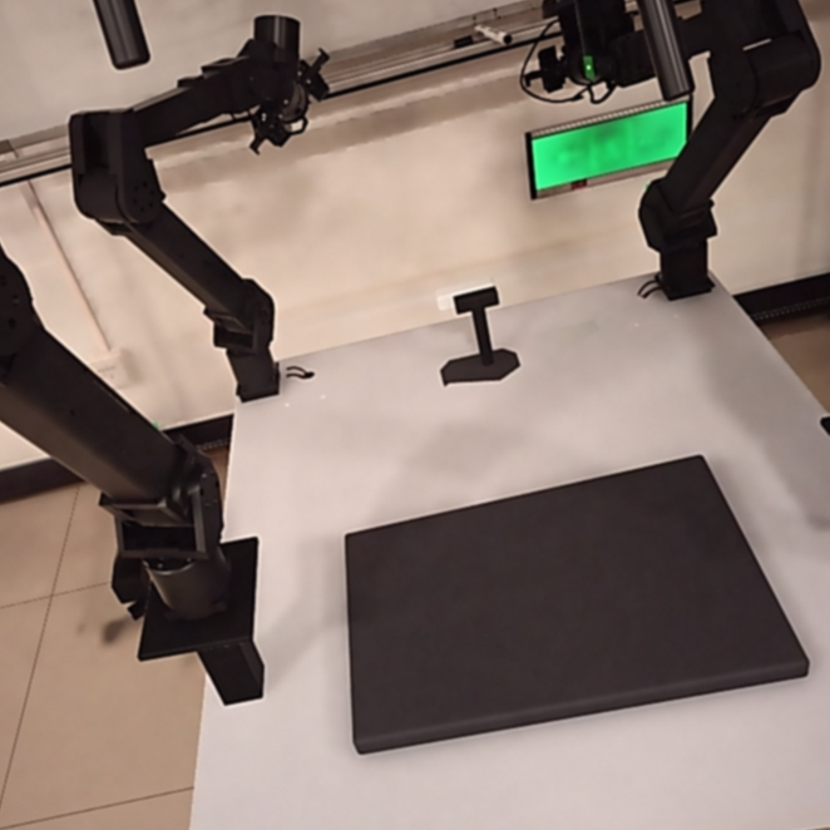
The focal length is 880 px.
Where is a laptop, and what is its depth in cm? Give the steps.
Pixel: (637, 593)
Endpoints: (348, 636), (759, 564)
Span in pixels = √((759 − 348)² + (636 − 564)²) = 417 px
True span ≈ 37.9 cm
Depth = focal length × true span / span in pixels = 880 × 37.9 / 417 = 80.0 cm
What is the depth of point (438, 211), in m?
2.07
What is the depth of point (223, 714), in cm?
83.5
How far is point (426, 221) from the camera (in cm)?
208.2
